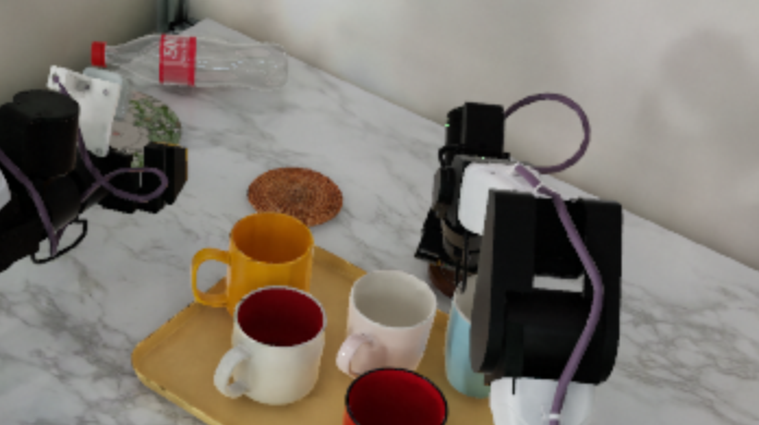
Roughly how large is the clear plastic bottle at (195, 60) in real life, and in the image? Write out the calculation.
Real span ≈ 22.6 cm
Opposite edges: (105, 54), (287, 68)
Span in pixels = √((287 - 105)² + (68 - 54)²) = 183 px
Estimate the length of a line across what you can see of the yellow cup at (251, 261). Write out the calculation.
Real span ≈ 12.5 cm
Opposite edges: (189, 279), (314, 244)
Span in pixels = √((314 - 189)² + (279 - 244)²) = 130 px
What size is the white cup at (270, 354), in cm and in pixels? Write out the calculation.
Real span ≈ 11.3 cm
Opposite edges: (261, 403), (283, 285)
Span in pixels = √((283 - 261)² + (403 - 285)²) = 120 px
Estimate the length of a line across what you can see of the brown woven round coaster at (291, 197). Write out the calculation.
Real span ≈ 10.7 cm
Opposite edges: (253, 182), (342, 206)
Span in pixels = √((342 - 253)² + (206 - 182)²) = 92 px
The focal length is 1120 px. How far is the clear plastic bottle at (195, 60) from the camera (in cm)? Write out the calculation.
Distance = focal length × real span / span in pixels = 1120 × 22.6 / 183 = 138.3 cm
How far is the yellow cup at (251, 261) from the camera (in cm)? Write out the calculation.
Distance = focal length × real span / span in pixels = 1120 × 12.5 / 130 = 107.7 cm
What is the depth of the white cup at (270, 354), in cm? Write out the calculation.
Distance = focal length × real span / span in pixels = 1120 × 11.3 / 120 = 105.5 cm
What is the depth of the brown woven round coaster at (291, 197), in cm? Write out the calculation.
Distance = focal length × real span / span in pixels = 1120 × 10.7 / 92 = 130.3 cm
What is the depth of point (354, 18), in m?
1.439
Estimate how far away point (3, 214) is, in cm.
92.9
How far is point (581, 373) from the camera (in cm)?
73.9
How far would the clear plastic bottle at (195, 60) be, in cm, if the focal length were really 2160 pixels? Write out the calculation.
Distance = focal length × real span / span in pixels = 2160 × 22.6 / 183 = 266.8 cm
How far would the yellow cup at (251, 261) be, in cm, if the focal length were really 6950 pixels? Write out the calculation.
Distance = focal length × real span / span in pixels = 6950 × 12.5 / 130 = 668.3 cm
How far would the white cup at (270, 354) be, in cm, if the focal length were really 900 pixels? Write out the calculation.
Distance = focal length × real span / span in pixels = 900 × 11.3 / 120 = 84.8 cm
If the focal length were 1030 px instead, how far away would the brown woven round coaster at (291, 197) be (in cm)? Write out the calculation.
Distance = focal length × real span / span in pixels = 1030 × 10.7 / 92 = 119.8 cm
